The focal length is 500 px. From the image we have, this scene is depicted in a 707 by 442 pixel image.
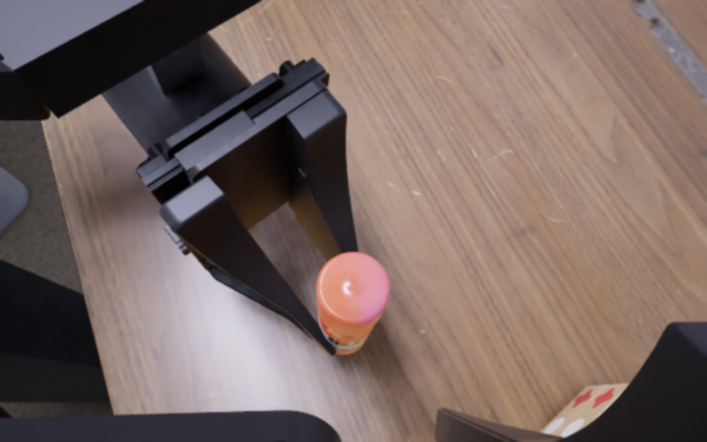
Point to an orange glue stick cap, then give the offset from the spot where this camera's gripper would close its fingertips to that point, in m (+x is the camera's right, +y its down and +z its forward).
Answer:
[366,288], offset (0.012, -0.038, 0.025)

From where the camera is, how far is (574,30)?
0.396 metres

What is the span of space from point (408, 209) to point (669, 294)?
0.178m

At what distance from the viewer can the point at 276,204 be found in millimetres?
267

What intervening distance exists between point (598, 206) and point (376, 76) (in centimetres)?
18.4

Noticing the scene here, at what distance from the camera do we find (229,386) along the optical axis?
0.298m

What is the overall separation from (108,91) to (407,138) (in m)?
0.204

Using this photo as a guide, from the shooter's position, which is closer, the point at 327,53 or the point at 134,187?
the point at 134,187

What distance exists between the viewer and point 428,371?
304mm

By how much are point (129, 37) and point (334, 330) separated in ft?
0.416

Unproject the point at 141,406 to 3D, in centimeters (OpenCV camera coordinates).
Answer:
(-12.4, 10.9, 29.3)

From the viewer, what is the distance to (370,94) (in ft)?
1.217

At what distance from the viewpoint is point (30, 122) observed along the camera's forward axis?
4.370ft

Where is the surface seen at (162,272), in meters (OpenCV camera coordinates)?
(-0.122, 0.033, 0.321)

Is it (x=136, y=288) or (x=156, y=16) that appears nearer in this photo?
(x=156, y=16)

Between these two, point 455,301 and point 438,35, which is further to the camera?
point 438,35

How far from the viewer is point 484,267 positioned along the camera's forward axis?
32.8 centimetres

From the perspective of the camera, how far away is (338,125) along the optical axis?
18.8 cm
